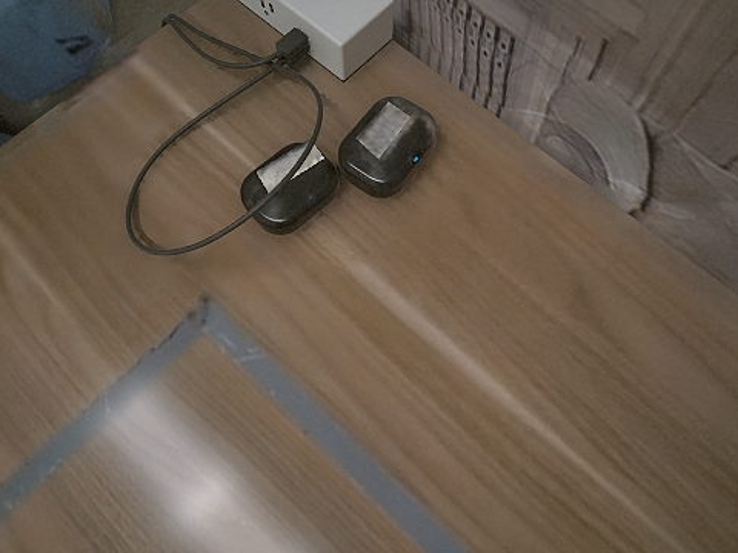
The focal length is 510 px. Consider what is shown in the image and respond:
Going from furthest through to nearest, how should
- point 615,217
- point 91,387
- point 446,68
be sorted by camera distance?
point 446,68
point 615,217
point 91,387

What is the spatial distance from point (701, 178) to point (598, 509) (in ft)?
0.701

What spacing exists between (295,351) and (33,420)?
18.1cm

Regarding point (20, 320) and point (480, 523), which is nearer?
point (480, 523)

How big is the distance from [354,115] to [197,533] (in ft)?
1.053

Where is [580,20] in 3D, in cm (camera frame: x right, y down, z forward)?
(11.8, -14.3, 28.8)

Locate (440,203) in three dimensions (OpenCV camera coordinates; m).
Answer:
(0.054, -0.056, 0.391)

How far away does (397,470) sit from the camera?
0.332 metres

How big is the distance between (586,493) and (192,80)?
428 millimetres

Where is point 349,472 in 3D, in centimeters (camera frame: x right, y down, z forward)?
(-1.2, 12.6, 33.2)

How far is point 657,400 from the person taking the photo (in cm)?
34.4

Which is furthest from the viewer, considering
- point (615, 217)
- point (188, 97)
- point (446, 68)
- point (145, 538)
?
point (446, 68)

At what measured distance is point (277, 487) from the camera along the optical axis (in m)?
0.329

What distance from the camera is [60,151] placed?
0.410m

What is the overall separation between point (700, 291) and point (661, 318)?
0.120 ft

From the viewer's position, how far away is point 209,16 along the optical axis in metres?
0.452

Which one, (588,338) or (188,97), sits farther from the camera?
(188,97)

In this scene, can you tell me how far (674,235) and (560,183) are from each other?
89 millimetres

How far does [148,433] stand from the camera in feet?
1.117

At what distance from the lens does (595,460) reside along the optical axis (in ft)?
1.091

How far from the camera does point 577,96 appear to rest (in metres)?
0.343

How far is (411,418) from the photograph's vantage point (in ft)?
1.121
